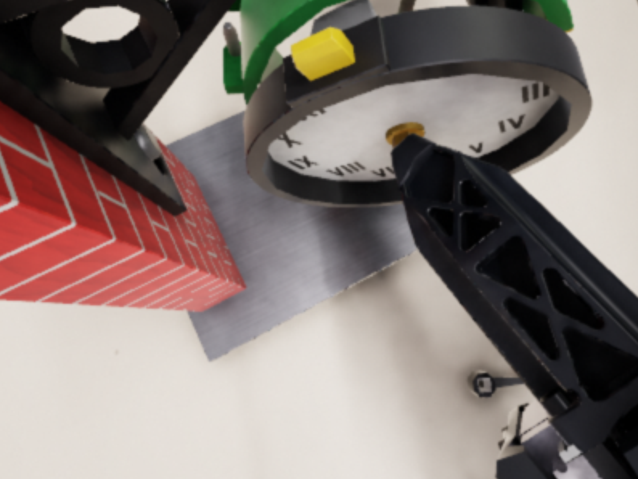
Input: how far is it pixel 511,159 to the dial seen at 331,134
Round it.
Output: 7 cm.
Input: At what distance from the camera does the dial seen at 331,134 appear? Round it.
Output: 11 cm.
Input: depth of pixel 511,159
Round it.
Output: 13 cm.
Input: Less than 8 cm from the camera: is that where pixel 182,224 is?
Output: No.
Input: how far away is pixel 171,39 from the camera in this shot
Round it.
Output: 8 cm.
